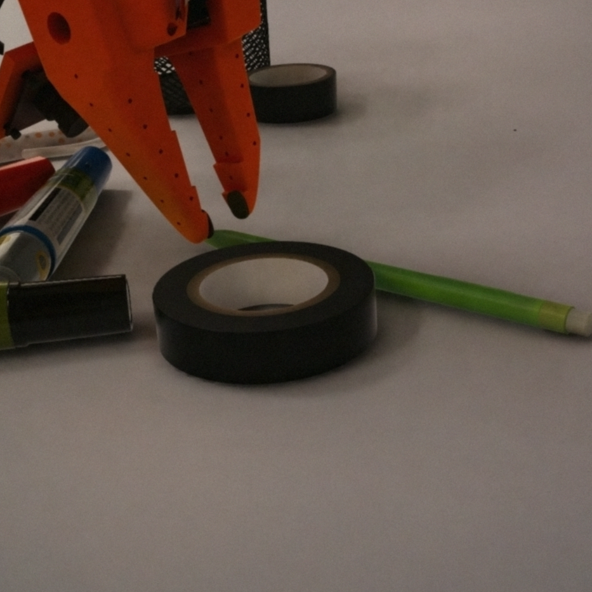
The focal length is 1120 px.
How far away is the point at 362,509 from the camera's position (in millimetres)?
247

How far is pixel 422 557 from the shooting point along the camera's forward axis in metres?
0.231

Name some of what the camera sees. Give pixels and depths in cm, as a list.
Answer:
- blue-capped marker (47, 215): 37.6 cm
- green writing instrument (542, 309): 31.5 cm

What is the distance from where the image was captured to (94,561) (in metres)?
0.237

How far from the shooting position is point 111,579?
0.231 metres

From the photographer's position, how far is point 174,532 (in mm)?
244

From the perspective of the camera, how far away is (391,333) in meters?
0.324

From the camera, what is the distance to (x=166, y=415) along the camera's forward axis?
0.952ft

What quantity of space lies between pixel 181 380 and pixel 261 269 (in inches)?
2.01

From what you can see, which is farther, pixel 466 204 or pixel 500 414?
pixel 466 204

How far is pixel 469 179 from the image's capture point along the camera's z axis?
17.38 inches

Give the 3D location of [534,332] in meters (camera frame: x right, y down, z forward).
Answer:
(0.068, 0.010, 0.318)

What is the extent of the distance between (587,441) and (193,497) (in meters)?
0.094

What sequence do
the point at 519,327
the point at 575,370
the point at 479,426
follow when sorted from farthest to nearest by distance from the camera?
the point at 519,327 → the point at 575,370 → the point at 479,426

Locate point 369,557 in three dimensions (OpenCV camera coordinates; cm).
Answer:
(1.5, 5.4, 23.2)

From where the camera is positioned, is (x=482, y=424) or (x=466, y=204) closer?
(x=482, y=424)

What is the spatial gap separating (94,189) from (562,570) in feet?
0.838

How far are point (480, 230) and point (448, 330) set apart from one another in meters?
0.079
